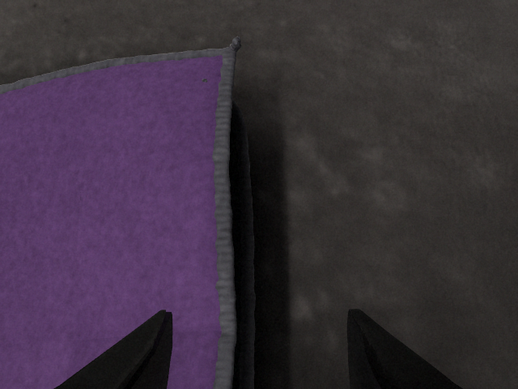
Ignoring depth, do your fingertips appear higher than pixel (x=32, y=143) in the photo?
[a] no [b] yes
a
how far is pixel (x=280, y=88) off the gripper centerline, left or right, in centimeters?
right 1.1 centimeters
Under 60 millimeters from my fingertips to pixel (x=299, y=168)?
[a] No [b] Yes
a
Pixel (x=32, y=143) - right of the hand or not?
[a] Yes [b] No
b
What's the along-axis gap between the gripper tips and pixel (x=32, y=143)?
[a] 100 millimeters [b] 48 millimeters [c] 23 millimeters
a
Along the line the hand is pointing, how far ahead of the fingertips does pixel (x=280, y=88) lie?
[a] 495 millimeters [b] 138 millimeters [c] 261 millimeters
b
